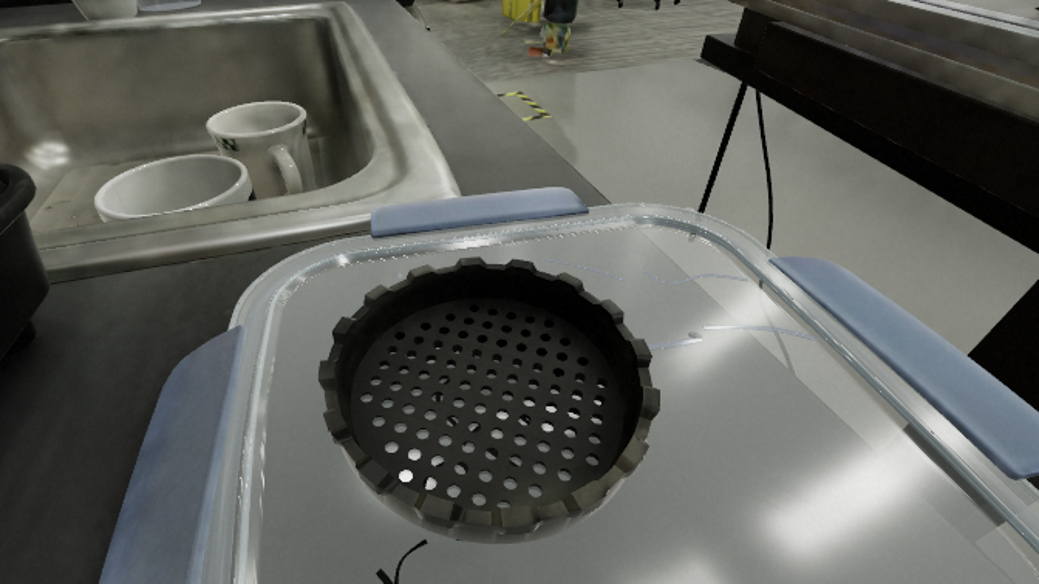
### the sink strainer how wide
2.7 inches, roughly.

